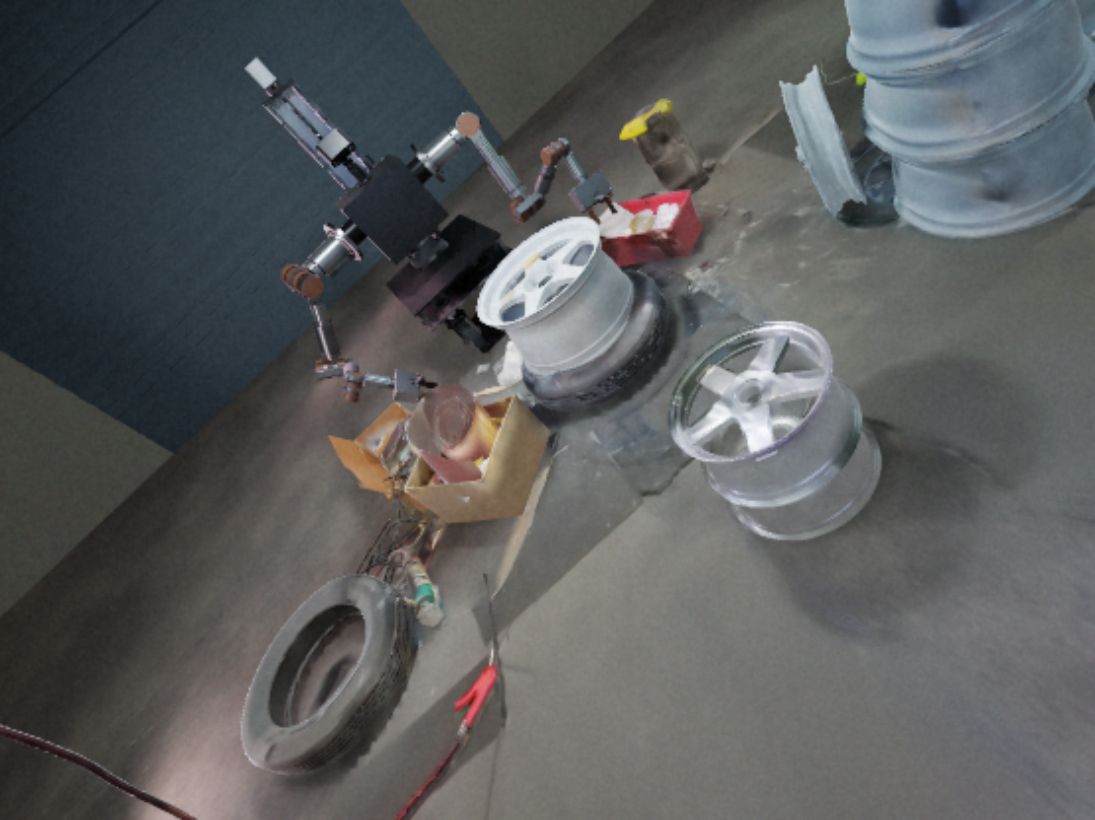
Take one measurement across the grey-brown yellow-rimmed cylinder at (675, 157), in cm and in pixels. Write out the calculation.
Actual size ≈ 36.3 cm
Opposite edges: (642, 108), (694, 185)
Apparent size = √((694 - 642)² + (185 - 108)²) = 93 px
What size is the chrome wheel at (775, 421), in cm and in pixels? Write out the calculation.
Actual size ≈ 41.5 cm
Opposite edges: (711, 344), (826, 483)
Apparent size = √((826 - 711)² + (483 - 344)²) = 180 px
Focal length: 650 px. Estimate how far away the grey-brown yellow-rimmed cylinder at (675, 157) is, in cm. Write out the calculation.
Distance = focal length · actual size / apparent size = 650 · 36.3 / 93 = 253.7 cm
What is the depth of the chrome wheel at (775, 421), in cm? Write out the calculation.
Distance = focal length · actual size / apparent size = 650 · 41.5 / 180 = 149.9 cm
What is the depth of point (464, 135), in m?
2.432
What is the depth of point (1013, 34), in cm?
135.7
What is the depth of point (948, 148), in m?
1.595
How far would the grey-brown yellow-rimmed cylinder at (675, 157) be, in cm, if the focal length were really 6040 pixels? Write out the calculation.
Distance = focal length · actual size / apparent size = 6040 · 36.3 / 93 = 2357.5 cm
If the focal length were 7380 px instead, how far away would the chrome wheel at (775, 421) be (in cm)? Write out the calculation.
Distance = focal length · actual size / apparent size = 7380 · 41.5 / 180 = 1701.5 cm
